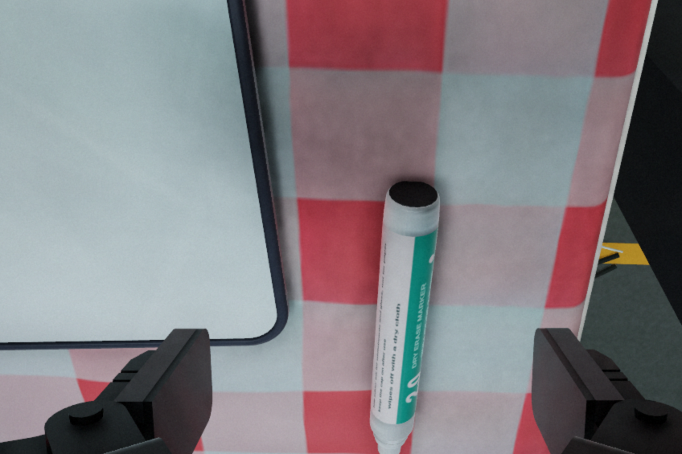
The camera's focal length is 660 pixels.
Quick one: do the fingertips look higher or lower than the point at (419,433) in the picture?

Higher.

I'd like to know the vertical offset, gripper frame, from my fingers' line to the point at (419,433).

Down: 69 millimeters.

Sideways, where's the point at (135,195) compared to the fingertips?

Left: 69 millimeters.

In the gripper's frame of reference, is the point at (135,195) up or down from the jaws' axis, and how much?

Up: 32 millimeters.

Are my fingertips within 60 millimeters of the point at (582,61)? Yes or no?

No.

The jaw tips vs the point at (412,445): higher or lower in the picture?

Higher.

